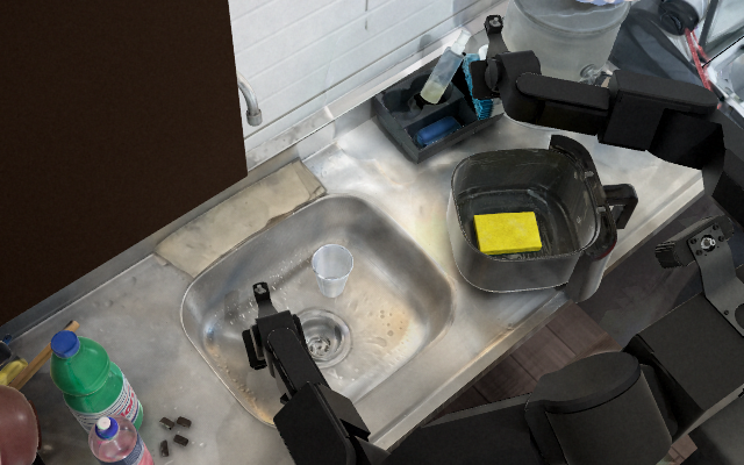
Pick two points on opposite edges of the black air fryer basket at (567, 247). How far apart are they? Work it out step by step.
Actual span ~ 33.1 cm
Opposite edges: (448, 202), (625, 226)
Span in the image = sqrt((625 - 448)**2 + (226 - 202)**2) = 179 px
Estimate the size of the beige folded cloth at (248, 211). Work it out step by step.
Actual span ~ 31.0 cm
Opposite edges: (172, 262), (310, 171)
Span in the image = sqrt((310 - 172)**2 + (262 - 171)**2) = 165 px
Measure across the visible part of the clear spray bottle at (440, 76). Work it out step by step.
Actual span ~ 10.9 cm
Opposite edges: (427, 100), (455, 52)
Span in the image = sqrt((455 - 427)**2 + (100 - 52)**2) = 56 px
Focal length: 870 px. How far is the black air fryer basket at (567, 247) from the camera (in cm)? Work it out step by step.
Depth = focal length * actual span / span in the image = 870 * 33.1 / 179 = 160.9 cm
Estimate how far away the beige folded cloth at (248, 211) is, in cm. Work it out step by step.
Depth = focal length * actual span / span in the image = 870 * 31.0 / 165 = 163.5 cm
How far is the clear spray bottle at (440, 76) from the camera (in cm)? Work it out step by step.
Depth = focal length * actual span / span in the image = 870 * 10.9 / 56 = 169.3 cm
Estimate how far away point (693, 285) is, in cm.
213.1
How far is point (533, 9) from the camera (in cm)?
155.4
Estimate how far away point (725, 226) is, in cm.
103.3
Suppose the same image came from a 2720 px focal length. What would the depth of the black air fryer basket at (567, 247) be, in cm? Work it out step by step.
Depth = focal length * actual span / span in the image = 2720 * 33.1 / 179 = 503.0 cm
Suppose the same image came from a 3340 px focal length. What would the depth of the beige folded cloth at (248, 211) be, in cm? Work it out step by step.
Depth = focal length * actual span / span in the image = 3340 * 31.0 / 165 = 627.5 cm
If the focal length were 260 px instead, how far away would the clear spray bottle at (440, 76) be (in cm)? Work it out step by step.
Depth = focal length * actual span / span in the image = 260 * 10.9 / 56 = 50.6 cm
